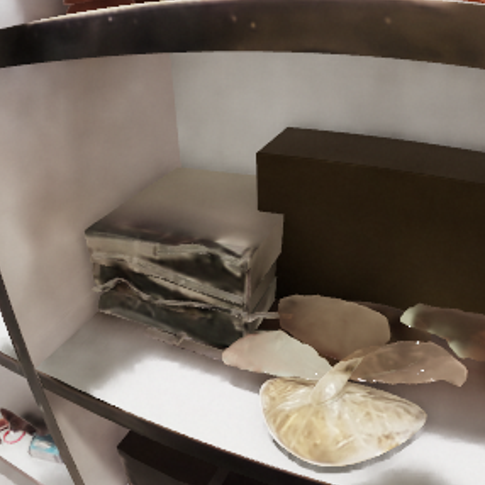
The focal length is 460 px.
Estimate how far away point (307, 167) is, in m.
0.424
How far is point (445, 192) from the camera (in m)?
0.364
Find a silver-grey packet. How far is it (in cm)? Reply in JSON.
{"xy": [207, 229], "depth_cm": 45.1}
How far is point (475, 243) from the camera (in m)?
0.367
